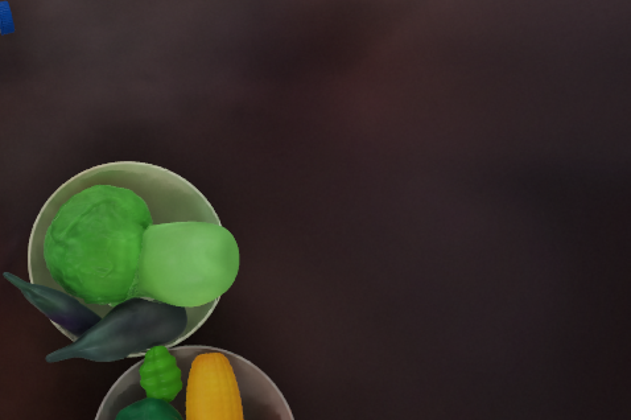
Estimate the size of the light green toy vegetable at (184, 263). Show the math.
Physical size ~ 8.3 cm
Edge pixels: (137, 260), (238, 267)
Size in pixels = sqrt((238 - 137)**2 + (267 - 260)**2) = 101 px
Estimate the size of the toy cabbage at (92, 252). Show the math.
Physical size ~ 9.8 cm
Edge pixels: (81, 298), (110, 185)
Size in pixels = sqrt((110 - 81)**2 + (298 - 185)**2) = 117 px
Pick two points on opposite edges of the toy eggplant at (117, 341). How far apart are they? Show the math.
Physical size ~ 3.8 cm
Edge pixels: (108, 313), (123, 357)
Size in pixels = sqrt((123 - 108)**2 + (357 - 313)**2) = 46 px
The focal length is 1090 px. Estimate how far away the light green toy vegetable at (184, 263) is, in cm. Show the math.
Depth = focal length * physical size / size in pixels = 1090 * 8.3 / 101 = 89.6 cm
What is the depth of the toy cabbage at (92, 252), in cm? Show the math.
Depth = focal length * physical size / size in pixels = 1090 * 9.8 / 117 = 91.3 cm
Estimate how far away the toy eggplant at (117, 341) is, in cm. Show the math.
Depth = focal length * physical size / size in pixels = 1090 * 3.8 / 46 = 90.0 cm
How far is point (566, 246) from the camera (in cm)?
104.4
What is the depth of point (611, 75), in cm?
110.9
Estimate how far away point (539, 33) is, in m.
1.11
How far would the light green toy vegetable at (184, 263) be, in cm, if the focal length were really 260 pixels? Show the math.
Depth = focal length * physical size / size in pixels = 260 * 8.3 / 101 = 21.4 cm
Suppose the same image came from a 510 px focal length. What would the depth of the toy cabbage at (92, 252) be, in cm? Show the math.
Depth = focal length * physical size / size in pixels = 510 * 9.8 / 117 = 42.7 cm
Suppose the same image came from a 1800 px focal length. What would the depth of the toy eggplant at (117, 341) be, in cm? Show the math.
Depth = focal length * physical size / size in pixels = 1800 * 3.8 / 46 = 148.7 cm
